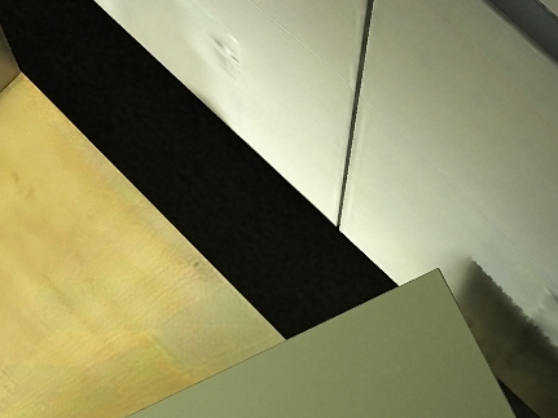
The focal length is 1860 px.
(1) How far does the point at 461,338 lie from the point of view of this shot? No need to be exact. Answer in a sentence.
Solution: The camera depth at the point at 461,338 is 1.4 m.
(2) How far does the point at 546,285 lie from the point of view of this shot? No need to be exact. Answer in a sentence.
Solution: The camera depth at the point at 546,285 is 1.3 m.
(3) How far does the point at 117,246 lie from the point of view of this shot? No need to be exact. Answer in a sentence.
Solution: The camera depth at the point at 117,246 is 2.2 m.
(4) How far does the point at 260,334 lie from the point of view of this shot? No need to be exact. Answer in a sentence.
Solution: The camera depth at the point at 260,334 is 2.2 m.
(5) How far does the point at 357,171 lie from the point of view of this shot? No need to be exact. Answer in a sentence.
Solution: The camera depth at the point at 357,171 is 1.5 m.
(6) How far does the point at 168,391 lie from the point of view of this shot? No need to be exact. Answer in a sentence.
Solution: The camera depth at the point at 168,391 is 2.1 m.
(7) Are the camera and the point at 150,228 separated by more than 4 m?
Solution: no
